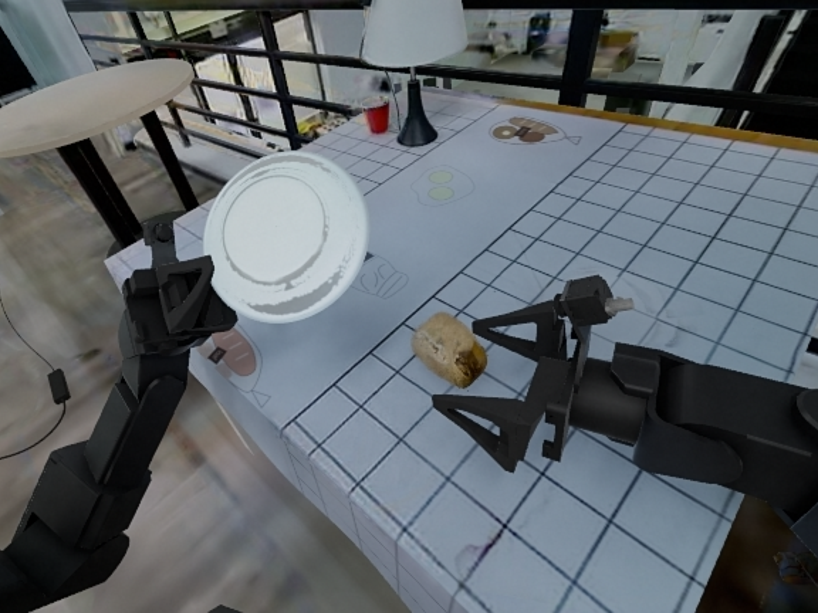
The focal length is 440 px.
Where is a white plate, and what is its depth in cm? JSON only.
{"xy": [254, 236], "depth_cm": 36.9}
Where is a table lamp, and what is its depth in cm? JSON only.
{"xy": [392, 47], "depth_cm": 84.5}
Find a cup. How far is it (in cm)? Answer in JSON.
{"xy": [381, 122], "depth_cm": 107.9}
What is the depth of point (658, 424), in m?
0.287
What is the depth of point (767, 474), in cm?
27.6
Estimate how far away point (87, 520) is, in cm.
50.8
